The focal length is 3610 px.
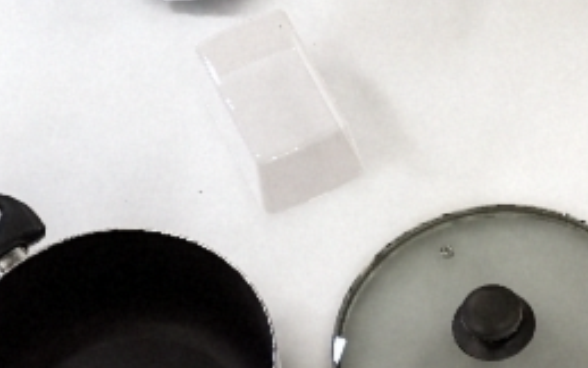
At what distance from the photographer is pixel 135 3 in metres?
2.927

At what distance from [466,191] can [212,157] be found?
20.5cm

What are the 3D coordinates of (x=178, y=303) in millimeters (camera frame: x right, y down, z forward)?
(-88, 90, 2731)

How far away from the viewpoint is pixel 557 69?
2.830 metres

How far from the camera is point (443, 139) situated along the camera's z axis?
2.807 metres

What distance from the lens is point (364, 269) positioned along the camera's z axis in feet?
8.973

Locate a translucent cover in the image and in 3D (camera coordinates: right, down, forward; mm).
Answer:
(291, 121), at (-2, -48, 2758)

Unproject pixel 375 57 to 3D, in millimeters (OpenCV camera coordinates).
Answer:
(65, -100, 2861)

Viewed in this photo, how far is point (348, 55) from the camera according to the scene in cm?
286.6

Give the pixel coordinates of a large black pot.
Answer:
(205, 350)

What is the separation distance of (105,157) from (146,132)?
3.8 cm

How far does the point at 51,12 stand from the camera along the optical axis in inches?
115.52

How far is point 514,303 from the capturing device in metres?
2.644

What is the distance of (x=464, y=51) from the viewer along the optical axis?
9.359 feet
